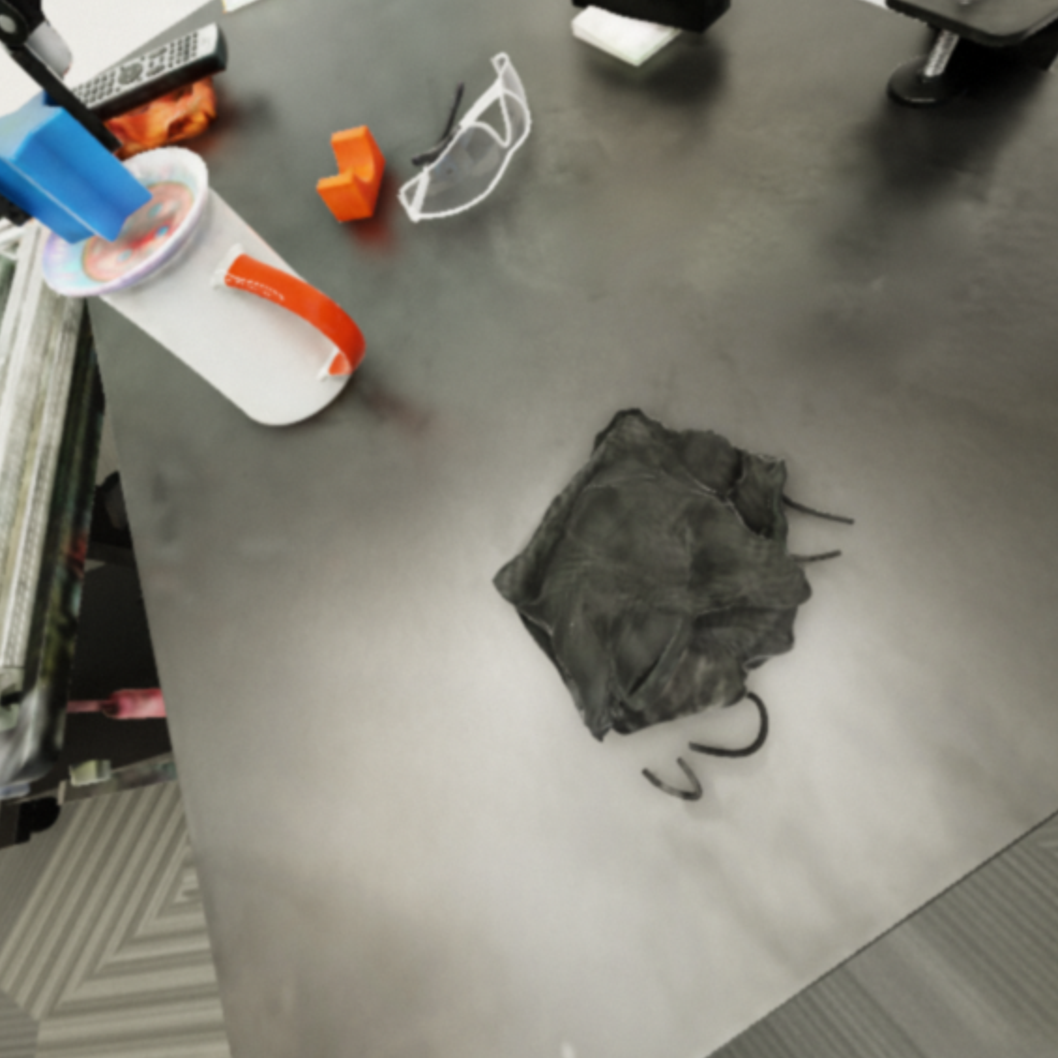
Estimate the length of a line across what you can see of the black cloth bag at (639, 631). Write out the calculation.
Physical size ≈ 14.0 cm
Opposite edges: (596, 739), (720, 434)
Apparent size = √((720 − 596)² + (739 − 434)²) = 329 px
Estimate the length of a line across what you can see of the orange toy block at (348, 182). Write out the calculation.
Physical size ≈ 7.2 cm
Opposite edges: (339, 222), (363, 125)
Apparent size = √((363 − 339)² + (222 − 125)²) = 100 px
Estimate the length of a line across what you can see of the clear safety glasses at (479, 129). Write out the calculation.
Physical size ≈ 11.4 cm
Opposite edges: (425, 216), (515, 73)
Apparent size = √((515 − 425)² + (216 − 73)²) = 169 px
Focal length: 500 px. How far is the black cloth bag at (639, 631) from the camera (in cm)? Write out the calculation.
Depth = focal length × physical size / apparent size = 500 × 14.0 / 329 = 21.3 cm
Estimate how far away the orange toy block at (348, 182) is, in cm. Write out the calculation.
Depth = focal length × physical size / apparent size = 500 × 7.2 / 100 = 36.0 cm
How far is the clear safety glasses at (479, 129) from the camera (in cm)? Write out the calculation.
Depth = focal length × physical size / apparent size = 500 × 11.4 / 169 = 33.7 cm
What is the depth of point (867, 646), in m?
0.201
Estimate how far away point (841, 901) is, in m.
0.174
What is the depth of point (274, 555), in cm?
28.7
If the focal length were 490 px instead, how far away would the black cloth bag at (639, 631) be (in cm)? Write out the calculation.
Depth = focal length × physical size / apparent size = 490 × 14.0 / 329 = 20.9 cm
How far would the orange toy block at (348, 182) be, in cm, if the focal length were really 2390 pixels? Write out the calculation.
Depth = focal length × physical size / apparent size = 2390 × 7.2 / 100 = 172.1 cm
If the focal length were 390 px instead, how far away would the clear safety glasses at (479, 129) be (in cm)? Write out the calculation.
Depth = focal length × physical size / apparent size = 390 × 11.4 / 169 = 26.3 cm
